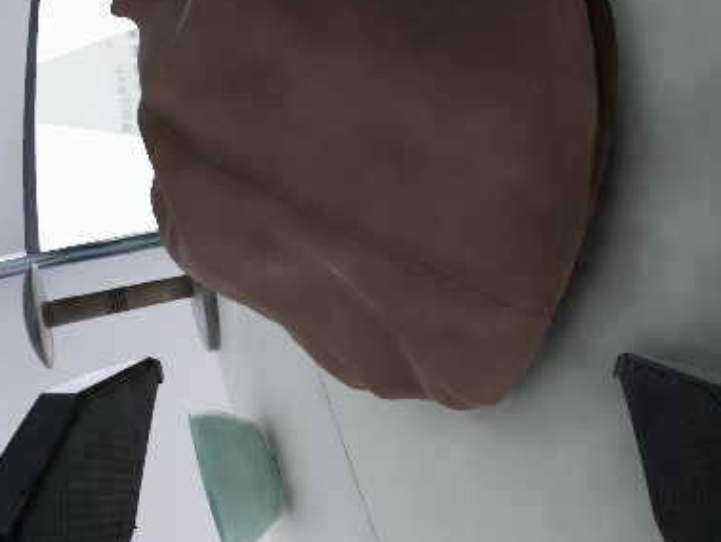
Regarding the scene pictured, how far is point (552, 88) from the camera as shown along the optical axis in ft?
0.294

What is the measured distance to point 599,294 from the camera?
11.7cm

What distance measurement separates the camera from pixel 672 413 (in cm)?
8.1

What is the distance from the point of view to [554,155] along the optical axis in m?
0.095

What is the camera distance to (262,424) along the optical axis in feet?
1.665

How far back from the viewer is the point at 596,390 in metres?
0.122

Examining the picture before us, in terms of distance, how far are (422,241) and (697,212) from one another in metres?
0.053

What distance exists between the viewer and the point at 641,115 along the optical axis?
3.87 inches

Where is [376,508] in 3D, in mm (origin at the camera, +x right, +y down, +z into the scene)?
(8, 113, 267)

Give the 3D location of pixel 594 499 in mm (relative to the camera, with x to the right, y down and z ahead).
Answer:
(56, 53, 125)

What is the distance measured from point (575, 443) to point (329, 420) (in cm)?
20.0

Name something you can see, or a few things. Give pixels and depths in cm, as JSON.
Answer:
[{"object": "brown cap", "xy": [370, 14], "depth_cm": 9.6}, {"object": "green bowl", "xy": [247, 468], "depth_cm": 43.6}, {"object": "dark hat stand", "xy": [138, 292], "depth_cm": 64.6}]

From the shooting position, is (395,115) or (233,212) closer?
(395,115)

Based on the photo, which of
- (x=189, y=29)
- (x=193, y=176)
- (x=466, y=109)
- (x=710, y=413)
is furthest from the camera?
(x=193, y=176)

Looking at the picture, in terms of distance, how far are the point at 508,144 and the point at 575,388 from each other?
0.063m

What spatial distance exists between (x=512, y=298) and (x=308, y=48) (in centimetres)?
6.0

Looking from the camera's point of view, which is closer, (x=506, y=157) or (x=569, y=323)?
(x=506, y=157)

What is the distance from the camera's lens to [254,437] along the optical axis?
0.464 meters
